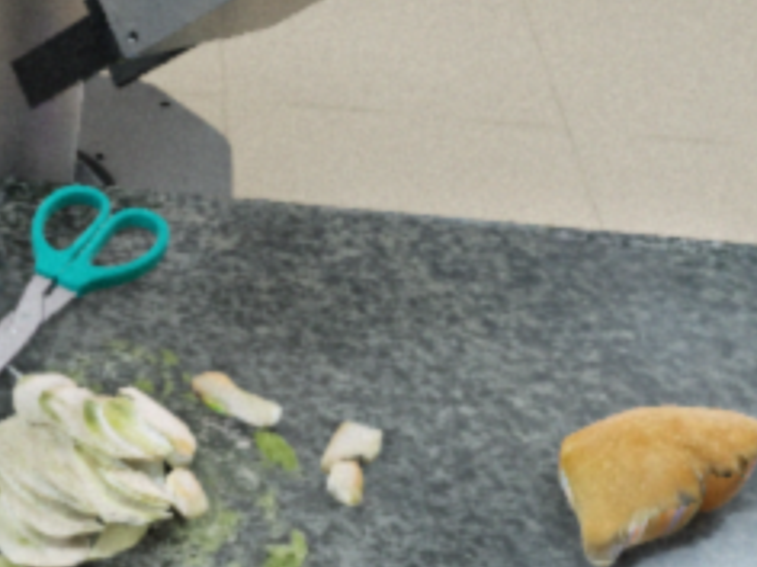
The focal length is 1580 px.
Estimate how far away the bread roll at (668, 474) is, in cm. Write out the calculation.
Physical size ~ 7.1 cm
Opposite edges: (635, 410), (692, 518)
Apparent size = sqrt((692 - 635)**2 + (518 - 410)**2) = 122 px
Distance from the camera = focal length * physical size / apparent size = 1580 * 7.1 / 122 = 92.0 cm
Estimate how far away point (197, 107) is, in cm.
261.4
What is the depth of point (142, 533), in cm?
88.6
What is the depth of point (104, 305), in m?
1.031
